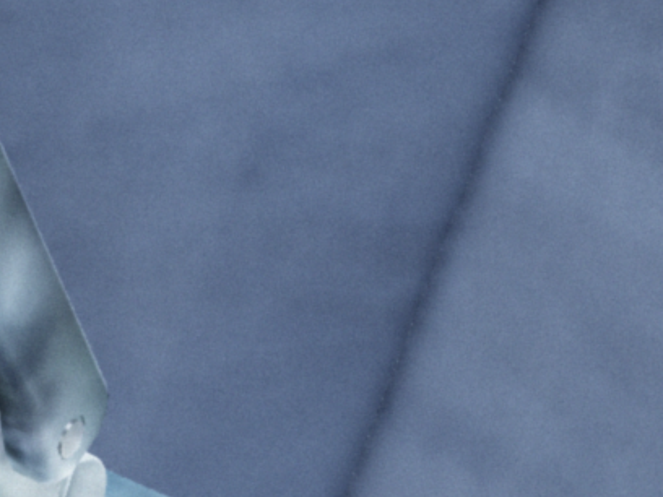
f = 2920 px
- sensor-to-spot at pixel (472, 93) distance: 570 mm
- range to the spot at pixel (124, 77): 515 mm
- the spot at pixel (130, 463) depth value: 551 mm
